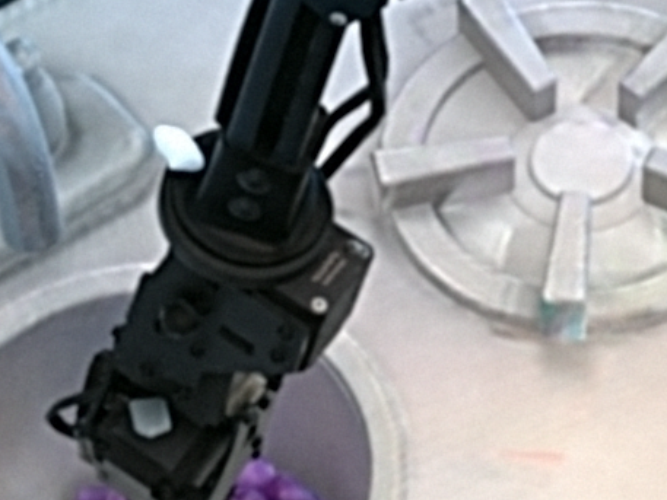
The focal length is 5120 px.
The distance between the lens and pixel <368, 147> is 1.7 metres.
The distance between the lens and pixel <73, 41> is 1.7 metres.
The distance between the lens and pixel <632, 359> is 1.6 metres.
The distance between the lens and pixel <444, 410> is 1.6 metres.
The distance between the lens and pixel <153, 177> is 1.7 metres.
